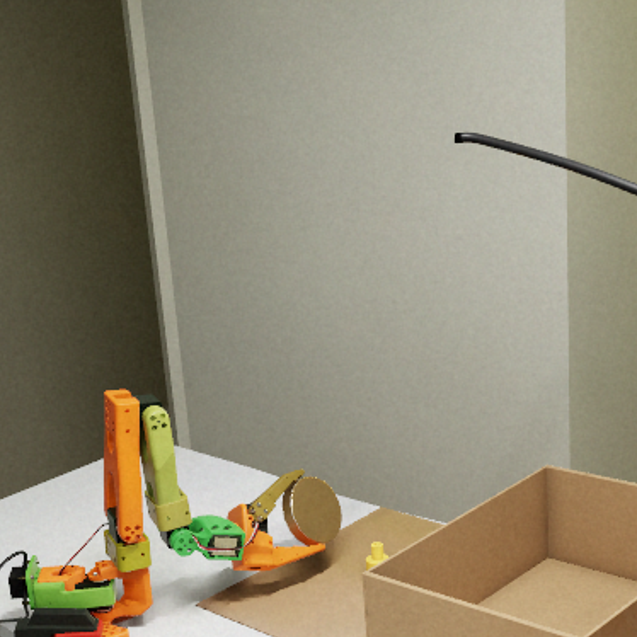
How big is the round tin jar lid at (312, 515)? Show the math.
True size ≈ 7.1 cm
Edges: (304, 477), (318, 543)
Size in the image = √((318 − 304)² + (543 − 477)²) = 67 px
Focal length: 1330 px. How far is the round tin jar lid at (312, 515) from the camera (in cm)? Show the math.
Depth = focal length × true size / size in the image = 1330 × 7.1 / 67 = 140.9 cm
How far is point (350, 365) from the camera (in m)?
2.133
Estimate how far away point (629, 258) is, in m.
1.938
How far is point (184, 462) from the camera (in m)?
1.804
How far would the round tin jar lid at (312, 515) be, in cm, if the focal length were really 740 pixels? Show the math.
Depth = focal length × true size / size in the image = 740 × 7.1 / 67 = 78.4 cm
